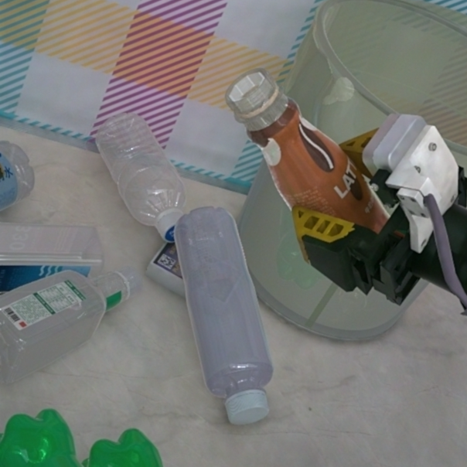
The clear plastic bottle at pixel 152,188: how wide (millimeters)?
60

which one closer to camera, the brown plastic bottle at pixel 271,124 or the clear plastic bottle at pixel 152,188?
brown plastic bottle

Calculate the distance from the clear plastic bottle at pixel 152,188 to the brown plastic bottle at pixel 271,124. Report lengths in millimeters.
362

